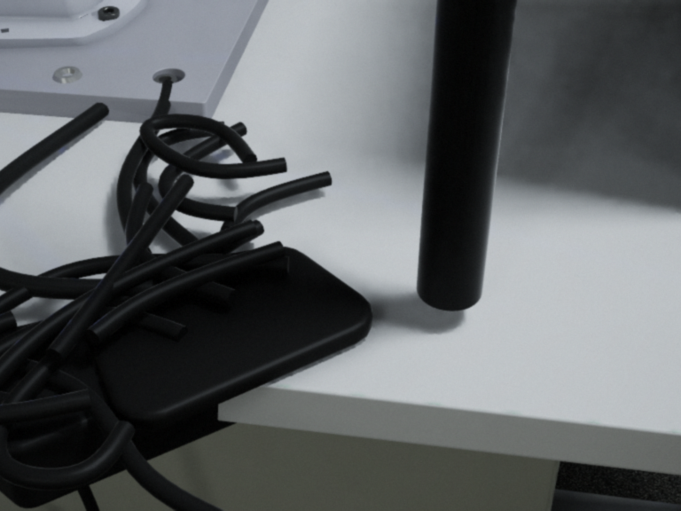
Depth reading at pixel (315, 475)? approximately 0.509 m
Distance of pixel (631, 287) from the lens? approximately 0.440 m
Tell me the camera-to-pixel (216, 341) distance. approximately 0.399 m
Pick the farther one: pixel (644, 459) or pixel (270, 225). pixel (270, 225)
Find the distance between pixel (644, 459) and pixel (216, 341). approximately 0.162 m
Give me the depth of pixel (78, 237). approximately 0.467 m
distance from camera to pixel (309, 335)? approximately 0.402 m
